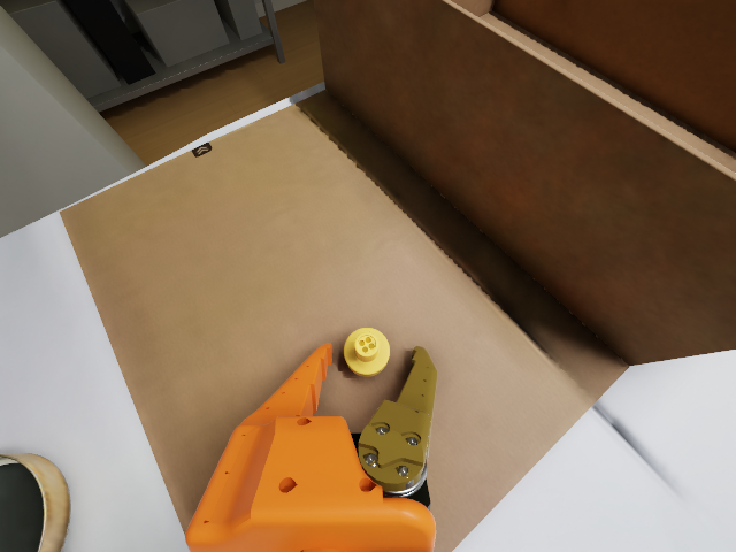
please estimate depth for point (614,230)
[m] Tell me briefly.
It's roughly 0.132 metres from the lens.
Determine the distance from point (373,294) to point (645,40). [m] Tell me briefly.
I'd say 0.303 metres.
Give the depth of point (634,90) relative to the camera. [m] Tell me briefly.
Depth: 0.263 metres.
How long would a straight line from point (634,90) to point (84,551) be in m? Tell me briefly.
It's about 0.484 metres.
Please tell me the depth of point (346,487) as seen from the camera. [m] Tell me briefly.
Approximately 0.078 metres.
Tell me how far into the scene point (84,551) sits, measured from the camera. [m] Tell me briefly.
Somewhere near 0.138 metres.
